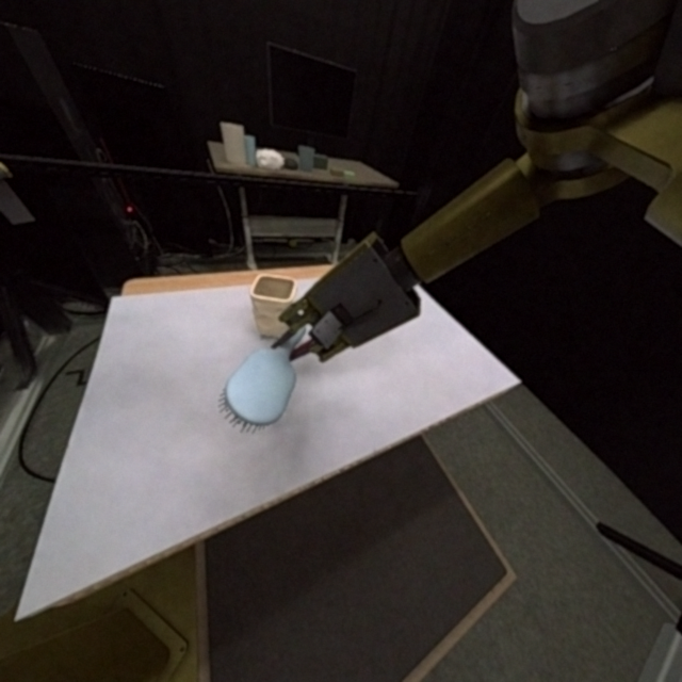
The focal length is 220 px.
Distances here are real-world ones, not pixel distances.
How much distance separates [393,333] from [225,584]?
22.99 inches

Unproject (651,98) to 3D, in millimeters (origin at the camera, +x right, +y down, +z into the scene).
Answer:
(129, -101, 91)

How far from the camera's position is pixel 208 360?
41.4 cm

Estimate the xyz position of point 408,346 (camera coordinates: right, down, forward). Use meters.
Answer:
(0.164, 0.014, 0.528)

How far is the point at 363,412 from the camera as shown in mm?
394

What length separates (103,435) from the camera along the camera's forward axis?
0.31 metres

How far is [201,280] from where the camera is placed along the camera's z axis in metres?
0.59

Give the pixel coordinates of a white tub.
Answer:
[238,146]

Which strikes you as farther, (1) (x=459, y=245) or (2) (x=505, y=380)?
(2) (x=505, y=380)

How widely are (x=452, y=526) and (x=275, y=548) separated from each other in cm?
38.3

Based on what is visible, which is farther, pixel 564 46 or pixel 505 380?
pixel 505 380

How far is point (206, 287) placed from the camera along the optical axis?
580 millimetres

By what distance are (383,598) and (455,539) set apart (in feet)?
0.63

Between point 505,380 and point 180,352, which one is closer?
point 180,352

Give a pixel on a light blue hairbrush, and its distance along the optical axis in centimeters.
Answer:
(255, 402), 22.6 centimeters

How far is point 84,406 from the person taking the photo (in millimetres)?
327

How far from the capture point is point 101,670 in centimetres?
30.6

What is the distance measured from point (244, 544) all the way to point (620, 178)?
2.182 ft

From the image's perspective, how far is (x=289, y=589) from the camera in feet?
1.27
